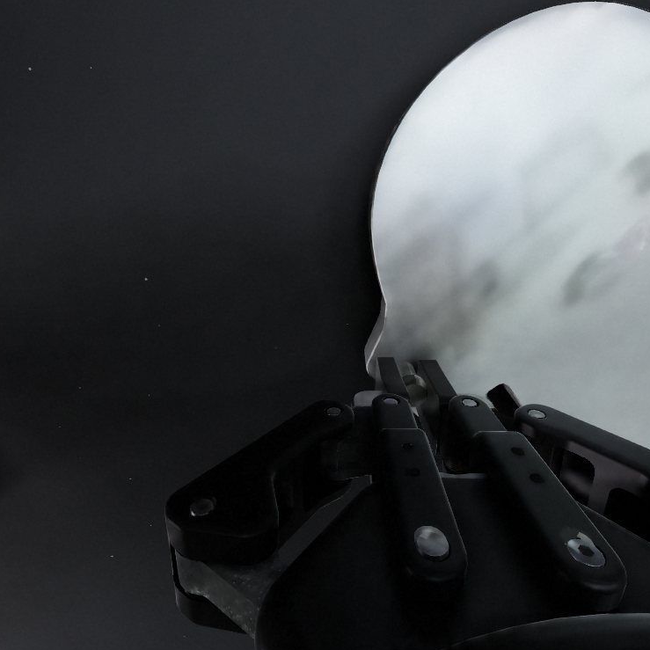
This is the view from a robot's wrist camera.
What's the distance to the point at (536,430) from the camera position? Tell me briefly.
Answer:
I'd estimate 0.113 meters.
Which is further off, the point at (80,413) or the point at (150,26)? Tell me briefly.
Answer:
Looks like the point at (80,413).
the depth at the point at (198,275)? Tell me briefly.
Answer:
The camera is 0.186 meters from the point at (198,275).
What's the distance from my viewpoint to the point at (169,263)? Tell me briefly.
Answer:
It's roughly 0.185 meters from the lens.
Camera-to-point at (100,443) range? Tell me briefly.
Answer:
Roughly 0.215 meters from the viewpoint.
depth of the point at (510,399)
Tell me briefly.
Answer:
The camera is 0.197 meters from the point at (510,399).
